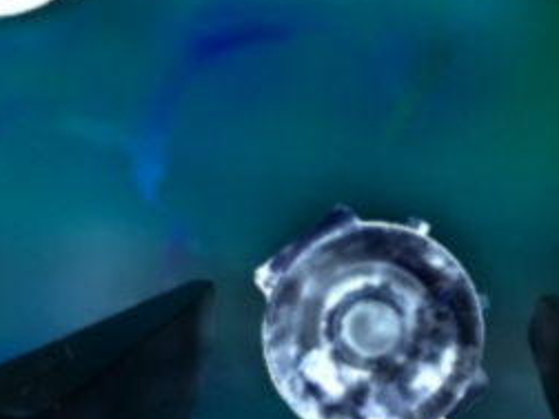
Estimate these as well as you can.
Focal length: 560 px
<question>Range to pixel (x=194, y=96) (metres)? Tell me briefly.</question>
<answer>The z-distance from the camera to pixel (x=194, y=96) is 0.131m.</answer>
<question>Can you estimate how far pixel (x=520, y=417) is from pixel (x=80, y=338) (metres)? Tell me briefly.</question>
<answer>Going straight from pixel (x=80, y=338) to pixel (x=520, y=417) covers 0.094m.</answer>
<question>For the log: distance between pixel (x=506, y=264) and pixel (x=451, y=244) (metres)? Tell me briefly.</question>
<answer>As the crow flies, pixel (x=506, y=264) to pixel (x=451, y=244) is 0.013m.</answer>
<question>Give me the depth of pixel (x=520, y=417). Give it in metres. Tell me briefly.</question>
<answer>Pixel (x=520, y=417) is at a depth of 0.117m.</answer>
